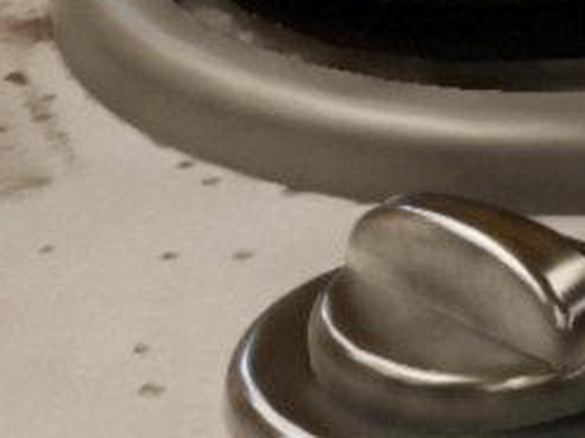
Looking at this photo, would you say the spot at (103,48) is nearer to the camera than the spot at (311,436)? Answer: No
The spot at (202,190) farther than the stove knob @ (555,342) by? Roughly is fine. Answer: 7 cm
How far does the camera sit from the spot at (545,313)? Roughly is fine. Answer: 43 cm
